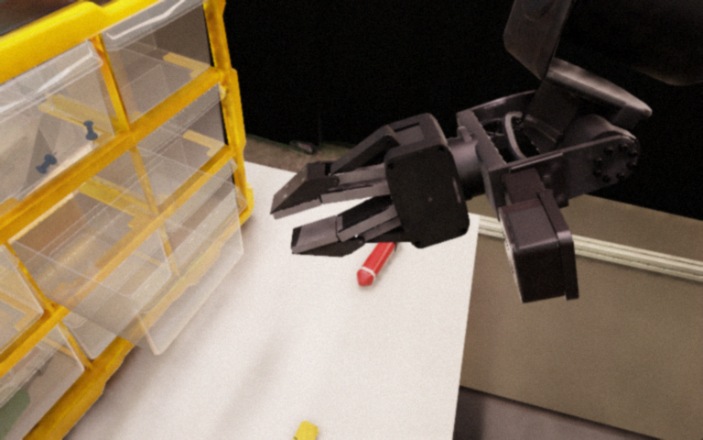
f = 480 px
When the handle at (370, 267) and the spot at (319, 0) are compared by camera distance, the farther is the spot at (319, 0).
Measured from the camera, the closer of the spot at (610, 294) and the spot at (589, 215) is the spot at (610, 294).
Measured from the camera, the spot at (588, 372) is 1.18 m away.
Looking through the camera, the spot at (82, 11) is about 0.31 m away.
